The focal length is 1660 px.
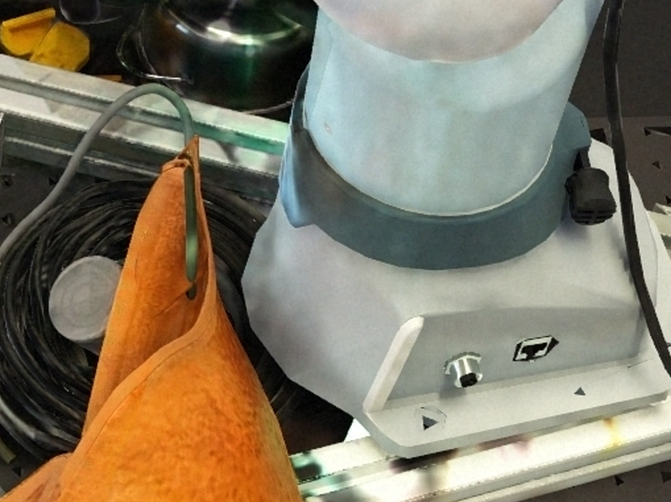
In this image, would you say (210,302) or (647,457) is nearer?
(210,302)

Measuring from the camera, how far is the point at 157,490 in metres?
0.720

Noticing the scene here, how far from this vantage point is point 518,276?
746 millimetres

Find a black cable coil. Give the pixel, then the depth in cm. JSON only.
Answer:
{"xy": [112, 236], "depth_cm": 85.3}

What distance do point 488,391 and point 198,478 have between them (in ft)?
0.521

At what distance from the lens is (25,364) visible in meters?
0.803

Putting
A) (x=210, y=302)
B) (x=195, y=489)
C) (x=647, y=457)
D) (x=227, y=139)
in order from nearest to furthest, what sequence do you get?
(x=195, y=489)
(x=210, y=302)
(x=647, y=457)
(x=227, y=139)

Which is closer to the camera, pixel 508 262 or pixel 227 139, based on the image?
pixel 508 262

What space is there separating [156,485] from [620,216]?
25.3 centimetres

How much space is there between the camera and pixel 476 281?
0.739 meters

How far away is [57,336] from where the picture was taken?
822 mm

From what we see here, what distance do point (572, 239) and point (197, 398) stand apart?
186 millimetres

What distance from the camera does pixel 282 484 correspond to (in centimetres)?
76.3

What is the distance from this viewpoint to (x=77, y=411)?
2.684ft

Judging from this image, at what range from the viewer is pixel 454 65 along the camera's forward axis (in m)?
0.637

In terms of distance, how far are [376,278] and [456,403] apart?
0.100 meters

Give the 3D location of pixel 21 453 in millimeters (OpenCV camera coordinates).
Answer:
(-154, 100, 818)

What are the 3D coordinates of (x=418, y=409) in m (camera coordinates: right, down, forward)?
(0.040, 0.076, 0.799)
